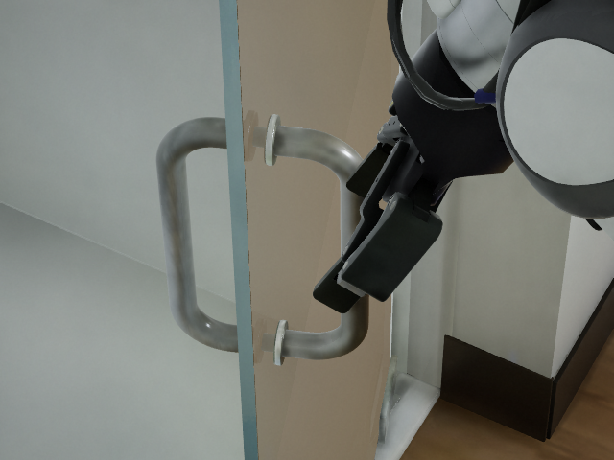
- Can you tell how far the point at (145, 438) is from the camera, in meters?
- 2.53 meters.
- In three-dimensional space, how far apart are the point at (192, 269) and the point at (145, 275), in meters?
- 1.31 meters.
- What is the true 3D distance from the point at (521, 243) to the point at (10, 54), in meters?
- 0.68 meters.
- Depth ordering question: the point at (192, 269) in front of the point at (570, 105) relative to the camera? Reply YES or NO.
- NO.
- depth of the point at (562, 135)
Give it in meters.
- 0.89 meters.
